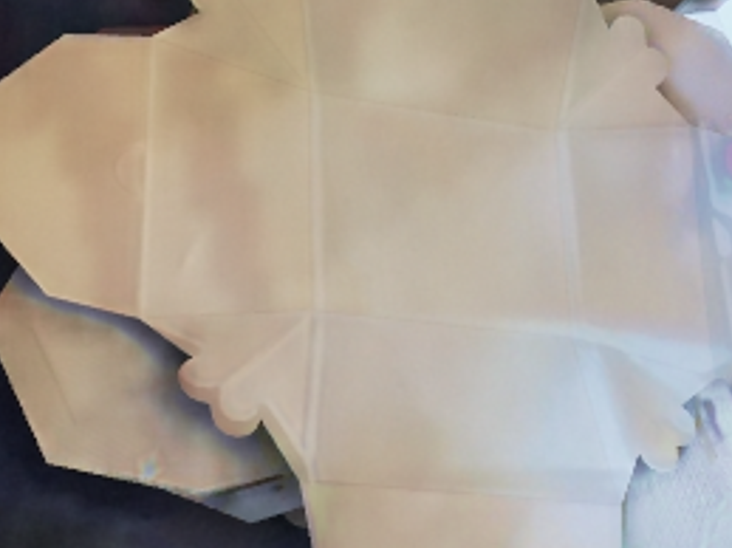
Which would the camera see as farther away: point column 552, row 35 or point column 371, row 461?
=> point column 552, row 35
How far off is point column 91, row 1 from point column 371, row 461 (cm)? A rough figure will do.
=> 24 cm
Could you tell me how far apart point column 264, row 453 and point column 346, row 216 really are (cm)? A rough figure will do.
=> 11 cm
Which is more close to camera, point column 91, row 1 or point column 264, row 453?
=> point column 264, row 453
